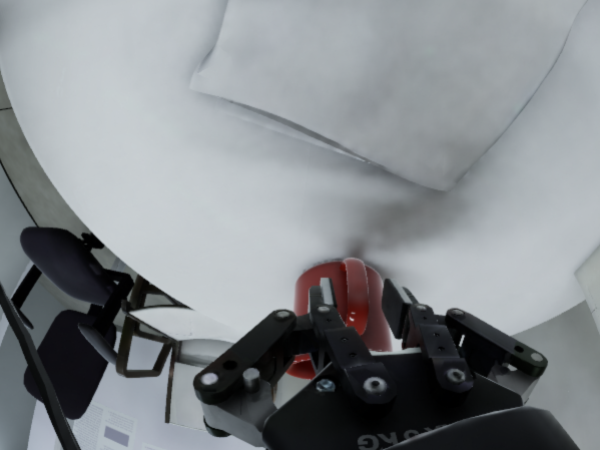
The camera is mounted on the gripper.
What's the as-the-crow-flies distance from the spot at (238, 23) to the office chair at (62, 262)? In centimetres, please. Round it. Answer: ~107 cm.
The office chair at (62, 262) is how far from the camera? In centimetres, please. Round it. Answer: ~71 cm.
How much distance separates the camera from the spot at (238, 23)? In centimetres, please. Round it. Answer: ~8 cm.
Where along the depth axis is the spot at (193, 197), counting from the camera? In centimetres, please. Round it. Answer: ~17 cm.
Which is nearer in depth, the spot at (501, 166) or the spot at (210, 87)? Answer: The spot at (210, 87).
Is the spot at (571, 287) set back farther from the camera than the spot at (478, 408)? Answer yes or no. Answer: Yes.
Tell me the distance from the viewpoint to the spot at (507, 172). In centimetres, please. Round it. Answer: ~14 cm.
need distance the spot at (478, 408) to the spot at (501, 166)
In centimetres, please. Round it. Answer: ~15 cm.
